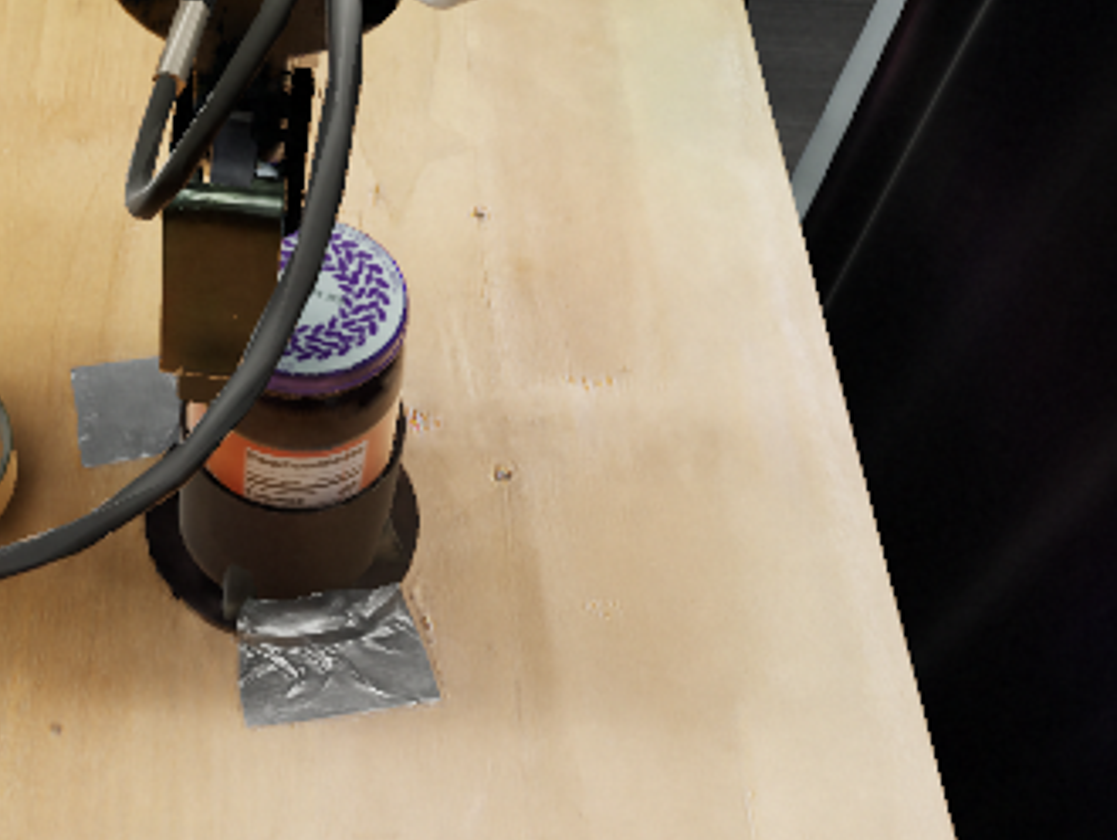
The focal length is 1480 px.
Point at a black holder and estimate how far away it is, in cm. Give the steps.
Location: (380, 530)
Edges: (159, 572), (412, 485)
Apparent size = sqrt((412 - 159)^2 + (572 - 485)^2) = 268 px
True size ≈ 10.3 cm
Depth = focal length * true size / apparent size = 1480 * 10.3 / 268 = 56.9 cm
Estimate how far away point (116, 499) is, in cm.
20.0
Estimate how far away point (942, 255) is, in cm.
110.3
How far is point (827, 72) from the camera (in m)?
2.056
